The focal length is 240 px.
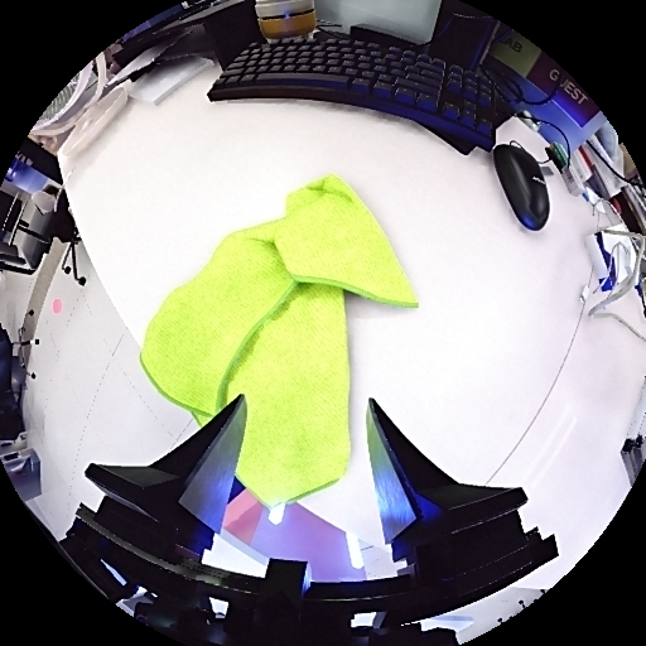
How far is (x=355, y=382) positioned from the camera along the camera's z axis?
173mm

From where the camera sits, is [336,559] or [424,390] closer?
[424,390]

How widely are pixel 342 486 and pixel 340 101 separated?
37.5 centimetres

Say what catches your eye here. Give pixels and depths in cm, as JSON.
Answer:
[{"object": "black computer mouse", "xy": [522, 169], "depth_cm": 14.5}, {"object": "yellow green rag", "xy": [210, 357], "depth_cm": 16.7}, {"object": "black keyboard", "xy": [300, 73], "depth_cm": 16.5}]

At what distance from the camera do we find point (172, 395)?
5.95 inches

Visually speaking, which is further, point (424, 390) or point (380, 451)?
point (424, 390)

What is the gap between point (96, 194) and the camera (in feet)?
0.69

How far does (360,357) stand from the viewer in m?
0.17

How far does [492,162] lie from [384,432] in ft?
0.97

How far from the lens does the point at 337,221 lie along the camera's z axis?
0.549ft

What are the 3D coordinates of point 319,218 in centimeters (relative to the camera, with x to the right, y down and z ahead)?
(-0.2, -7.6, 16.4)

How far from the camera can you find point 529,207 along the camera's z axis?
151mm

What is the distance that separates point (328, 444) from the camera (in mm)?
161

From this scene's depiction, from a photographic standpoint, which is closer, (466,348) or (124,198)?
(466,348)

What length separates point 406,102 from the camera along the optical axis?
162mm

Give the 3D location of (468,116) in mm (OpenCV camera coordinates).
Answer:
(146, -206, 146)

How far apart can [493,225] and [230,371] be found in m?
0.27

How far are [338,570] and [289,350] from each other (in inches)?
21.03
